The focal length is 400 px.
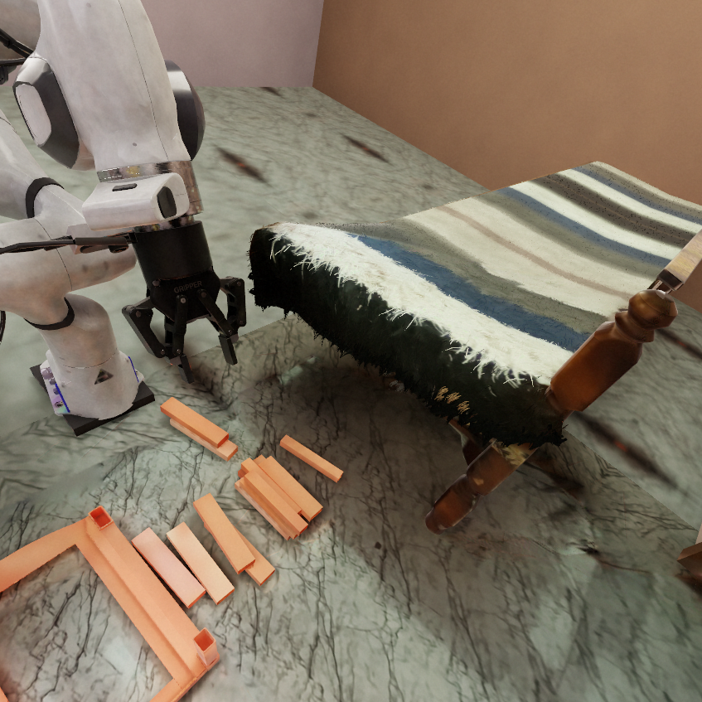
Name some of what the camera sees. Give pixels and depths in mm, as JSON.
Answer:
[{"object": "striped bedding", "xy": [450, 336], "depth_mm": 621}, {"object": "orange leg", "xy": [148, 542], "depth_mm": 649}]

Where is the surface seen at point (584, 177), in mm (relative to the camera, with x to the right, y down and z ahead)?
(813, -576, 1541)

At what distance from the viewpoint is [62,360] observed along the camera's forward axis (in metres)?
0.710

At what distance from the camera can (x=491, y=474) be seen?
642 mm

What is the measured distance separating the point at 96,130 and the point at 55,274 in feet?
1.065

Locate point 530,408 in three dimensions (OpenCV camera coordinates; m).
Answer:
(0.242, 0.085, 0.542)

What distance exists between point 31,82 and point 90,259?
0.295 m

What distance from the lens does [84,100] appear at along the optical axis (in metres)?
0.361

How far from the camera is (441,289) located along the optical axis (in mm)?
729

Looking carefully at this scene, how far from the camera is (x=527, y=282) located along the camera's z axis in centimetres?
86.0

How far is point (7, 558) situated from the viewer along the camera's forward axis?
58.0 centimetres

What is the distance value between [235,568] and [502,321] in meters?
0.625

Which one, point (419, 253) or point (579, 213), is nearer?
point (419, 253)

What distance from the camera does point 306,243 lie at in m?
0.723

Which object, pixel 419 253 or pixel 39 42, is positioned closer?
pixel 39 42

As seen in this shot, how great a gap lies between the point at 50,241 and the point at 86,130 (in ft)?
0.340

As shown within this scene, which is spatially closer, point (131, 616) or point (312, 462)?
point (131, 616)

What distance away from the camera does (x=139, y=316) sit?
0.420m
